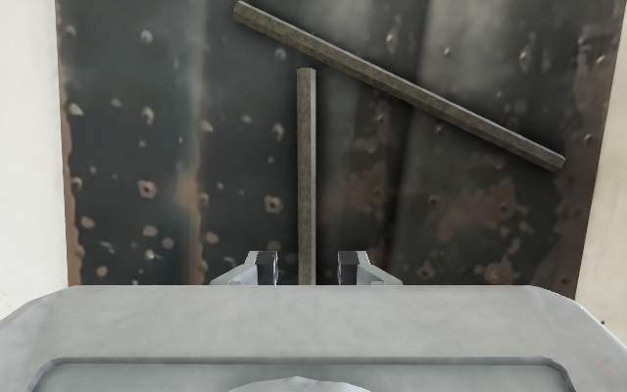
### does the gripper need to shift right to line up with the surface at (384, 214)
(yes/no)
yes

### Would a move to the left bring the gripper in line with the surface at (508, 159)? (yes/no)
no

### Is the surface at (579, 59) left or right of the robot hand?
right

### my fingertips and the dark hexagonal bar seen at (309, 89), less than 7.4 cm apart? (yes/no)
no

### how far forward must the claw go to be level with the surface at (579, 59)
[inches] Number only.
1.4

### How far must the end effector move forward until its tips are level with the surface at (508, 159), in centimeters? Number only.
2.6

